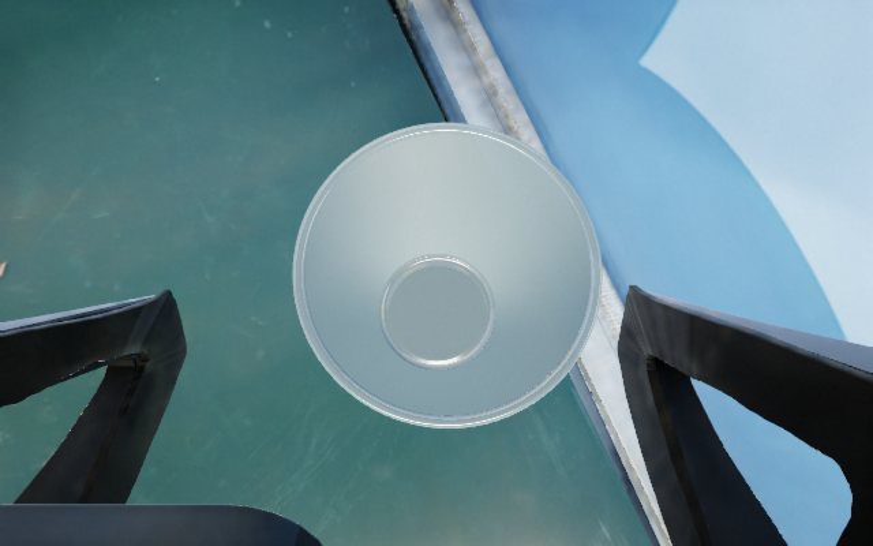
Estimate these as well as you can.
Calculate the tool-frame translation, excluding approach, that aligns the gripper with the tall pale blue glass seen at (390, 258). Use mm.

14 mm to the left, 44 mm down

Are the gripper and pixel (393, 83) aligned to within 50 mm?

yes

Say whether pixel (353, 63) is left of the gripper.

yes

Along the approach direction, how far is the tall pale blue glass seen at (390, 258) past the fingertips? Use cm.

about 12.9 cm

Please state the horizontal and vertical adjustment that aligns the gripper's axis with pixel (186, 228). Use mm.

129 mm to the left, 43 mm down

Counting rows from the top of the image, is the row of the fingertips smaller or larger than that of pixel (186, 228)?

larger

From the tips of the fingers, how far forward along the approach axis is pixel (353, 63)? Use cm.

about 22.7 cm

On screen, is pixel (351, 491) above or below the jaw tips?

below

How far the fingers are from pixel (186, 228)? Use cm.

about 21.6 cm

